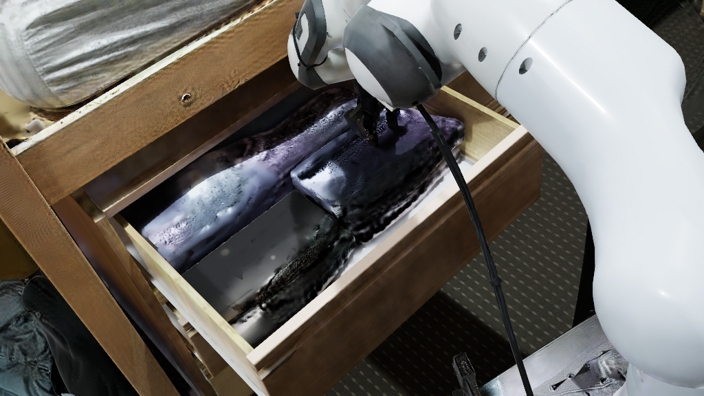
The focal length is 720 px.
the surface at (x=91, y=383) vs the surface at (x=545, y=372) closest ... the surface at (x=545, y=372)
depth to the surface at (x=485, y=216) ... 1.20 m
more distant: the surface at (x=509, y=258) or the surface at (x=326, y=232) ... the surface at (x=509, y=258)
the surface at (x=550, y=42) depth estimate ... 0.49 m
distance camera to the surface at (x=225, y=349) ... 1.15 m
